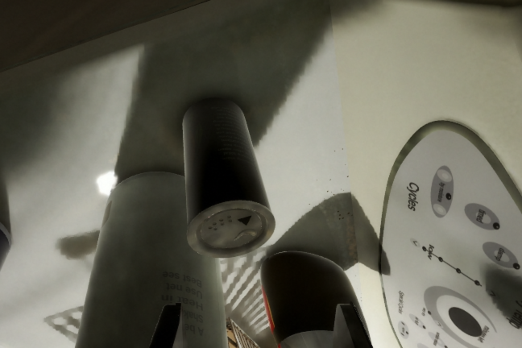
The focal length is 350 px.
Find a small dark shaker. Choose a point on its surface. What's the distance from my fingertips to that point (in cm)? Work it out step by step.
Where the fingertips would meet: at (258, 315), depth: about 13.0 cm
Small dark shaker: at (215, 180), depth: about 15.9 cm
Forward = object depth - fingertip depth = 15.9 - 13.0 = 2.9 cm
Right of the fingertips: about -1.9 cm
Down from the fingertips: about -5.0 cm
Straight-line distance = sqrt(forward^2 + right^2 + down^2) = sqrt(2.9^2 + (-1.9)^2 + (-5.0)^2) = 6.1 cm
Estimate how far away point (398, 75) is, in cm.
17.6
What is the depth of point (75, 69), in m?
0.194
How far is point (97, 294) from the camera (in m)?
0.183
